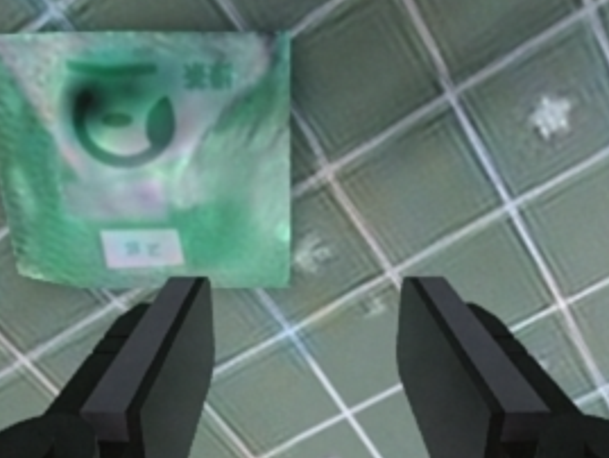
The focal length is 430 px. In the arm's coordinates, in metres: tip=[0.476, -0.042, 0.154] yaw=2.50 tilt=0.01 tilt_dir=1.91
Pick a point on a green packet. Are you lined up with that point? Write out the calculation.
Green packet: pixel (146, 139)
Going straight down, the gripper lands at: (299, 208)
Offset right in the image ≈ -0.051 m
Offset up in the image ≈ 0.026 m
Image right, in the arm's axes = (cos(yaw), sin(yaw)) = (cos(2.50), sin(2.50)) = (-0.801, 0.598)
Image up, in the arm's axes = (-sin(yaw), cos(yaw)) = (-0.598, -0.801)
Move = offset right · image right + offset up · image up = -0.051 · (-0.801, 0.598) + 0.026 · (-0.598, -0.801) = (0.025, -0.051) m
New position = tip + move = (0.476, -0.042) + (0.025, -0.051) = (0.501, -0.093) m
Distance to move = √(0.025² + (-0.051)²) = 0.057 m
Lined up (within 0.02 m)? 0.057 ≥ 0.02, so no
